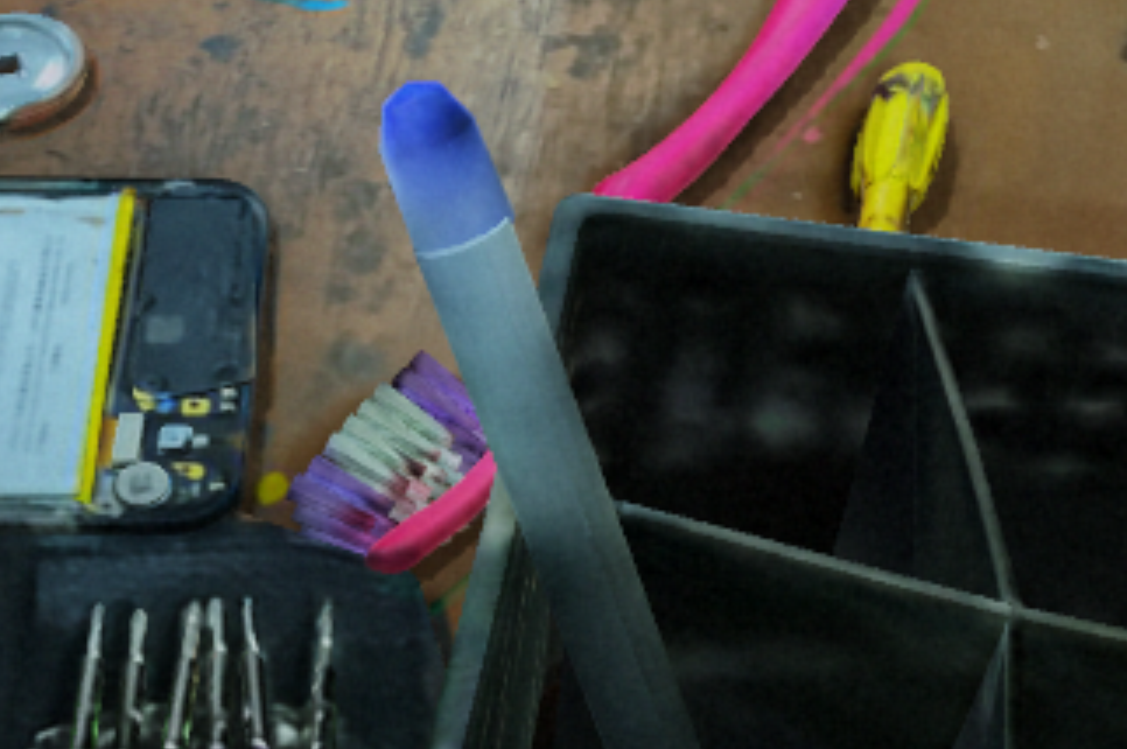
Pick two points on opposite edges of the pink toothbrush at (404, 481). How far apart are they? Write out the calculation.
Actual size: about 2.2 cm
Edges: (346, 423), (454, 531)
Size in pixels = sqrt((454 - 346)^2 + (531 - 423)^2) = 153 px
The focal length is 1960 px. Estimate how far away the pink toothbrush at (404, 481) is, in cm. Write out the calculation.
Depth = focal length * actual size / size in pixels = 1960 * 2.2 / 153 = 28.2 cm
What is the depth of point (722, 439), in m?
0.214
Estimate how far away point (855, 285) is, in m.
0.191
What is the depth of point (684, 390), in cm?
20.9
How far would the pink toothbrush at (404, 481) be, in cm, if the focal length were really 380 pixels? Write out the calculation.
Depth = focal length * actual size / size in pixels = 380 * 2.2 / 153 = 5.5 cm
